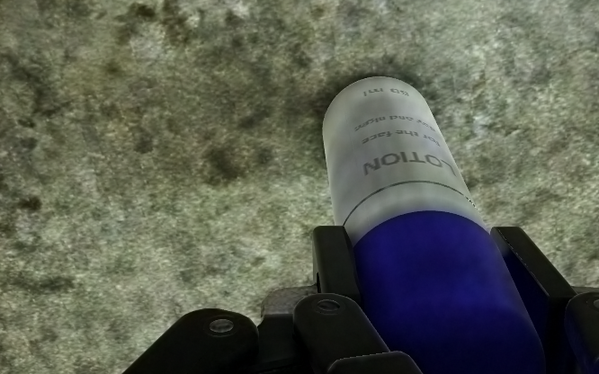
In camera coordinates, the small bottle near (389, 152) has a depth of 0.179 m.
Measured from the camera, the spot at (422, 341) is 0.125 m away.
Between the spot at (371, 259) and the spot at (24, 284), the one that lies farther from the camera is the spot at (24, 284).
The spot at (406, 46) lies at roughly 0.225 m from the camera.
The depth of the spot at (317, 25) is 0.220 m.
